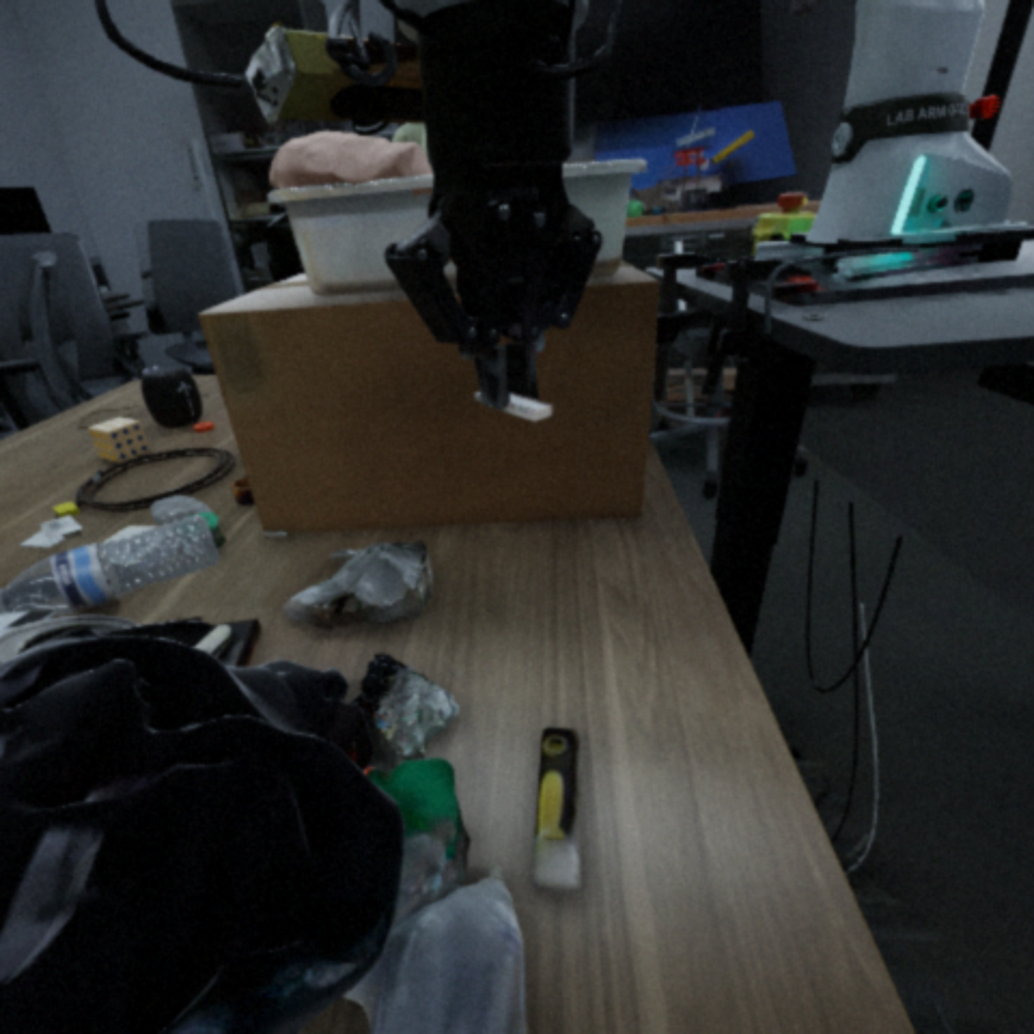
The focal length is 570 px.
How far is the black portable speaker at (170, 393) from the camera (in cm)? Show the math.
True size: about 10.7 cm
Edge pixels: (162, 368), (181, 426)
Size in the image = sqrt((181 - 162)^2 + (426 - 368)^2) = 61 px
Distance from the camera = focal length * true size / size in the image = 570 * 10.7 / 61 = 100.0 cm
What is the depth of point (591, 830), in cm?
34.5
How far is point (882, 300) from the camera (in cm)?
59.5
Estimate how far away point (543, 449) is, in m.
0.629
